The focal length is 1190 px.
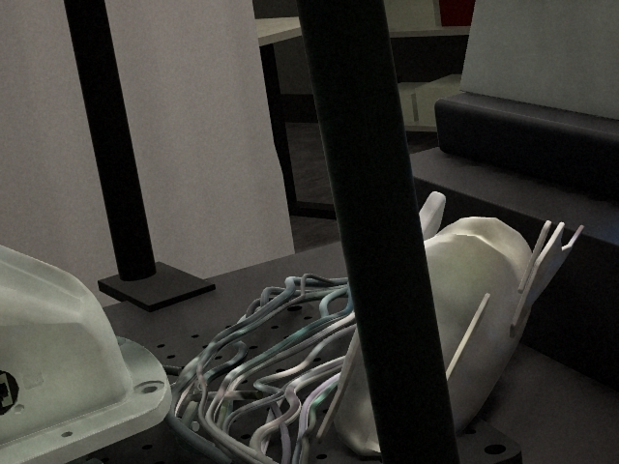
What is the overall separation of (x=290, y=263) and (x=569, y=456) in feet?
1.36

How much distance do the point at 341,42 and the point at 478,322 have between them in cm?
25.4

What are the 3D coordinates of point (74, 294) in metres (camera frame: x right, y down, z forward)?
(-0.120, 0.032, 0.612)

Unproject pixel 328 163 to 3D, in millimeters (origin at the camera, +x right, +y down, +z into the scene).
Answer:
(6, -22, 385)

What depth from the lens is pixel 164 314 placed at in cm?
92.4

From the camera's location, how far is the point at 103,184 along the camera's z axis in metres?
0.98

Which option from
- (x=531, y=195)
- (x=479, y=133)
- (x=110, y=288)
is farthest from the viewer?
(x=110, y=288)

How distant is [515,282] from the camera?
0.66 metres

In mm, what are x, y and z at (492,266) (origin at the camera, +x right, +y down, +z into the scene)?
(99, 19, 645)

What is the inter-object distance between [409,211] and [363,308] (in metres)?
0.04

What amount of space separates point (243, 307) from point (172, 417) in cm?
27.2

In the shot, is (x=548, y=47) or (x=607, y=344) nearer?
(x=607, y=344)

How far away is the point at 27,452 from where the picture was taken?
0.58 meters

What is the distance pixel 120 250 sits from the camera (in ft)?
3.27

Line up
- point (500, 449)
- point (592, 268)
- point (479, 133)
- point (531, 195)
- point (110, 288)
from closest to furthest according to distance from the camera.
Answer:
point (500, 449), point (592, 268), point (531, 195), point (479, 133), point (110, 288)

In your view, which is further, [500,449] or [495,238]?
[495,238]

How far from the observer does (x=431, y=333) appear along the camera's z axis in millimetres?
399

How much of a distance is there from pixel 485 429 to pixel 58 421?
0.22 meters

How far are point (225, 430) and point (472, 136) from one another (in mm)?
308

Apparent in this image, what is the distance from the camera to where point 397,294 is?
0.39 metres

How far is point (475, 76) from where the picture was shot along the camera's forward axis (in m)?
0.87

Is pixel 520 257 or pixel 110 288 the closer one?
pixel 520 257

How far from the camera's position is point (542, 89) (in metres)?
0.79
